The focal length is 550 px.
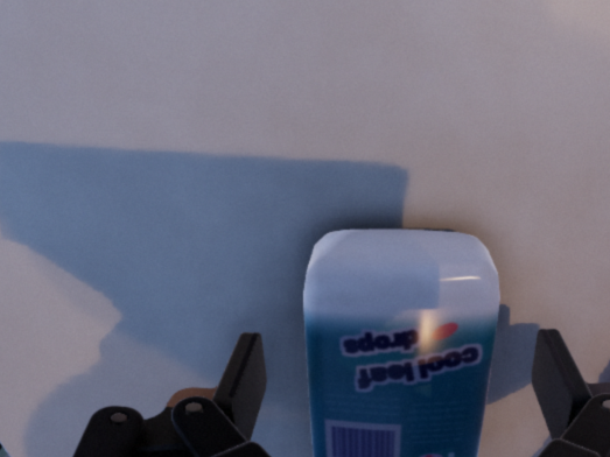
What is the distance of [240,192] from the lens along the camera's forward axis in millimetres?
185

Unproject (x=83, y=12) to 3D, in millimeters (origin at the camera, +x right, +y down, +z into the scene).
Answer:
(-79, -71, 170)

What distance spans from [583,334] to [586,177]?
0.06 m

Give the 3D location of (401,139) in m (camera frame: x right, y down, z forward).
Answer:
(0.030, -0.028, 0.171)

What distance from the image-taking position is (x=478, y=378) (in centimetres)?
16.2

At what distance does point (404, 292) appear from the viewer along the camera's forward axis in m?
0.15

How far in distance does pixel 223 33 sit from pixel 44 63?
7.0cm

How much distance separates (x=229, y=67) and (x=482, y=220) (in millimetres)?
97

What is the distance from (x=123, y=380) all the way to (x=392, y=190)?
141mm

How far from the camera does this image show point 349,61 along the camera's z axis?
6.46 inches

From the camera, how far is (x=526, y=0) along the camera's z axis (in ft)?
0.49

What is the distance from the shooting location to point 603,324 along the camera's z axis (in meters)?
0.19

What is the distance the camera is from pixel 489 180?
0.17 metres

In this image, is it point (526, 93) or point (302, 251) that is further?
point (302, 251)

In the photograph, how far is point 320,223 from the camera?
0.18 m
